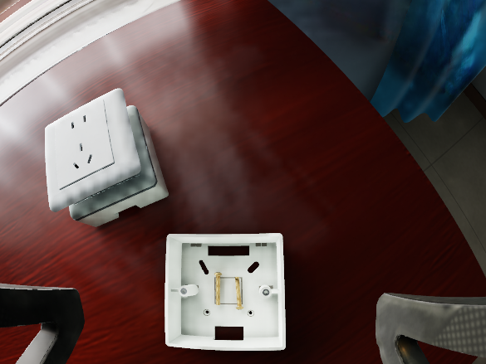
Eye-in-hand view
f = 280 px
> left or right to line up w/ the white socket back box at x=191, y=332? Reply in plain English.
Left, as far as I can tell.
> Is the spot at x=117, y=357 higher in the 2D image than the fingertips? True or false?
False.
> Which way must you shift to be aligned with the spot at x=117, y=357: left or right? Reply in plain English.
That's left.
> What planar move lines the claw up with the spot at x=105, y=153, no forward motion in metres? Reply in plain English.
Roughly 0.10 m to the left and 0.05 m up.
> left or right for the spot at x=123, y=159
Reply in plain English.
My answer: left.
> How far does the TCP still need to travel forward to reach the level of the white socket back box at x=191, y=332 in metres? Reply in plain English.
It's 0.13 m.
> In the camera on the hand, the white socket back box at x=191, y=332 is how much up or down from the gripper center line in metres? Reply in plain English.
The white socket back box at x=191, y=332 is 0.10 m down.
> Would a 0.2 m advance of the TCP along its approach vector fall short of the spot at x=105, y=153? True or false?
false
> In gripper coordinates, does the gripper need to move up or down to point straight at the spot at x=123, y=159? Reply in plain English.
In the gripper frame, pointing straight at the spot at x=123, y=159 requires the gripper to move up.
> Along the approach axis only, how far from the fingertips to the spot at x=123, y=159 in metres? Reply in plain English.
I'd say 0.12 m.
